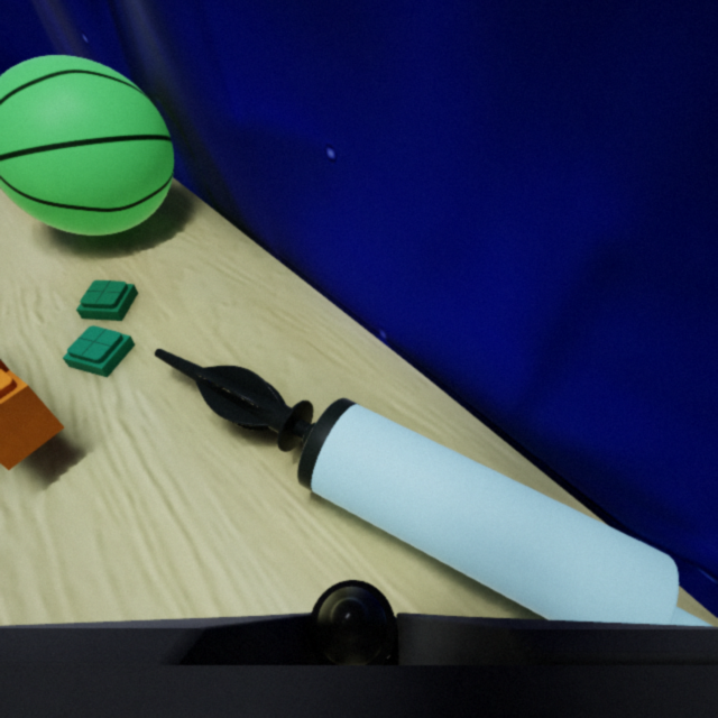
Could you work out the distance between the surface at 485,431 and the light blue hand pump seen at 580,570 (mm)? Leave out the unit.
108
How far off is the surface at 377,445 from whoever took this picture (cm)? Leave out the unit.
22.5
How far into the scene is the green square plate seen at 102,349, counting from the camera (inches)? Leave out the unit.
12.4
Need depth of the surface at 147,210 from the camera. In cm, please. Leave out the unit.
39.7
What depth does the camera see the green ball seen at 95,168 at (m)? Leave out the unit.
0.342
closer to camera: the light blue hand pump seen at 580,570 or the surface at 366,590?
surface at 366,590
